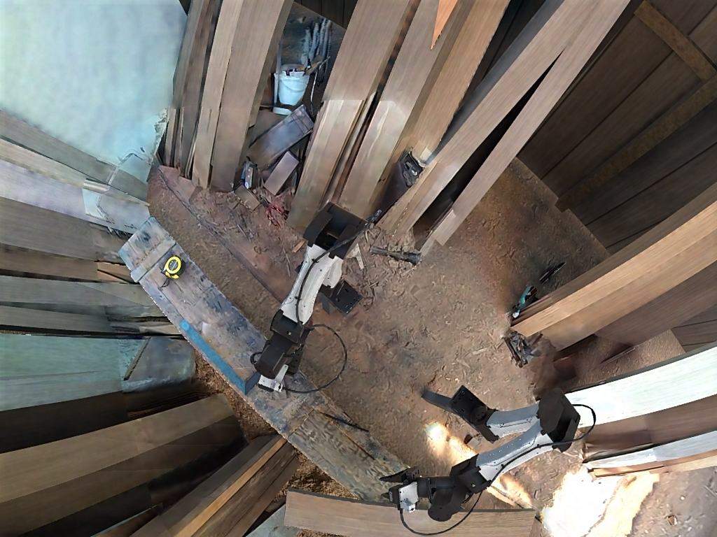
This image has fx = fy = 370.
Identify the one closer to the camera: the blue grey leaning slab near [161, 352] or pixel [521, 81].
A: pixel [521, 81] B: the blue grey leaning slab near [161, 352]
A

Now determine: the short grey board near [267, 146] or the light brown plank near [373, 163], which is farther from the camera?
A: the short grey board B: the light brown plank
A

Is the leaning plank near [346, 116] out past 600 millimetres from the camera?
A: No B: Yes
B

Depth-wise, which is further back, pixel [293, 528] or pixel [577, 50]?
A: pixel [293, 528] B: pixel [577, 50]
A

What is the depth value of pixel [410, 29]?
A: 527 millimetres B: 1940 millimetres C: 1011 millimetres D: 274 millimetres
C

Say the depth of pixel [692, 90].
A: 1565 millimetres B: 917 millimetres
B

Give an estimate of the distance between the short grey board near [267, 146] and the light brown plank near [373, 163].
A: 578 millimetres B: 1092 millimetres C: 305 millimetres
A

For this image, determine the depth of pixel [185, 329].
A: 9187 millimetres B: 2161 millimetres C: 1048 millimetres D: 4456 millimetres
C

